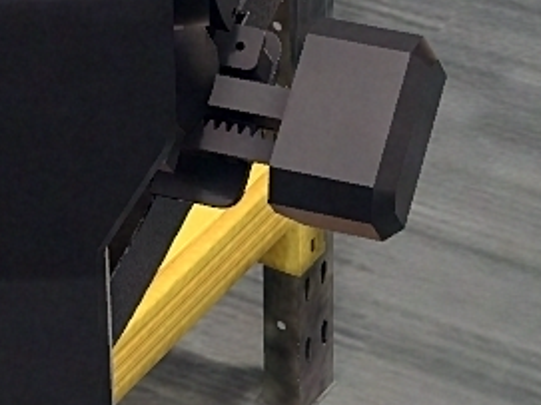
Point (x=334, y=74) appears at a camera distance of 1044 mm.
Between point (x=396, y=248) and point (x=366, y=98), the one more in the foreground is point (x=366, y=98).
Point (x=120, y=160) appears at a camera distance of 667 mm.
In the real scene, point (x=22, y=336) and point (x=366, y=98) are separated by 363 mm, point to point.
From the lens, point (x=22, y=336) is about 689 mm away.
